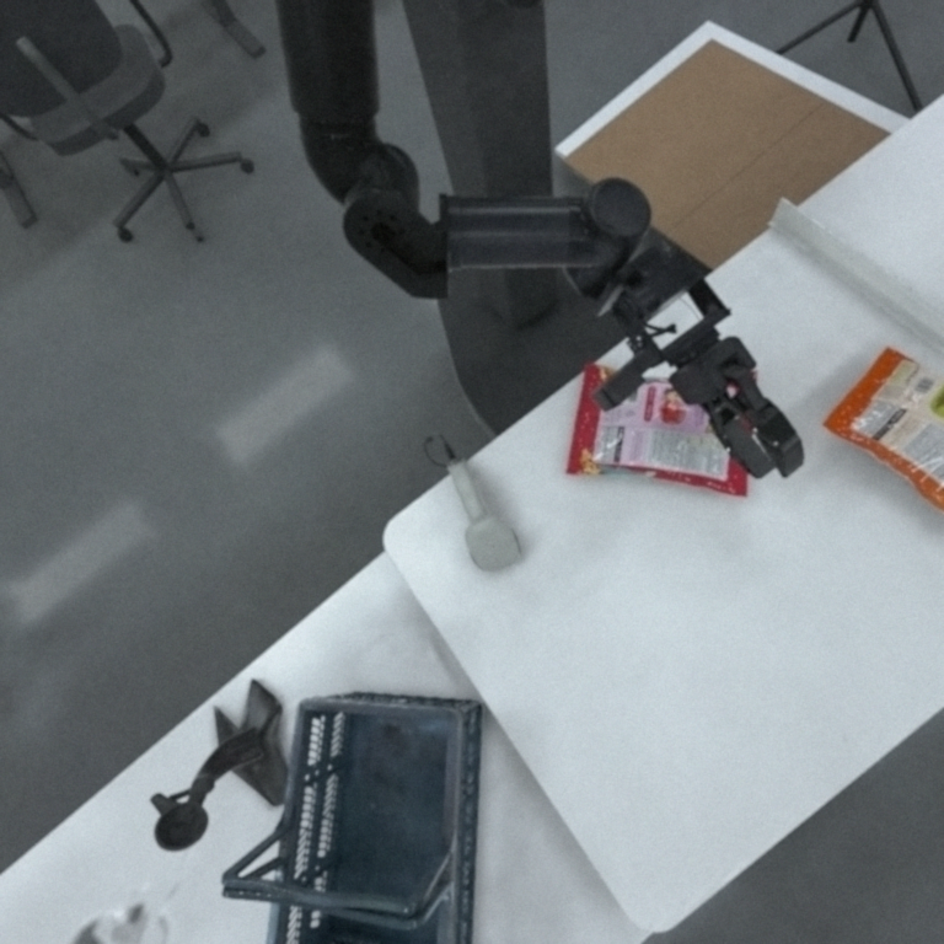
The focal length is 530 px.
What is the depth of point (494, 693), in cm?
71.3
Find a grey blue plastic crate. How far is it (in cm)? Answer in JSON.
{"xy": [393, 852], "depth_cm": 71.2}
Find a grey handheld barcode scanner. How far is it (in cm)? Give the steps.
Position in the image: (498, 545)
Edge pixels: (458, 457), (502, 568)
Size in the image = √((502 − 458)² + (568 − 457)²) = 119 px
Actual size ≈ 17.0 cm
Depth = focal length × actual size / size in the image = 530 × 17.0 / 119 = 75.7 cm
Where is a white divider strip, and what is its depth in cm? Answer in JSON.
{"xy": [809, 241], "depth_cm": 80.9}
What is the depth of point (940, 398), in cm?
64.9
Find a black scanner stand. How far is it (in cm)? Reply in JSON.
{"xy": [251, 762], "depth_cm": 76.2}
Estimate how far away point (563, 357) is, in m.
1.360
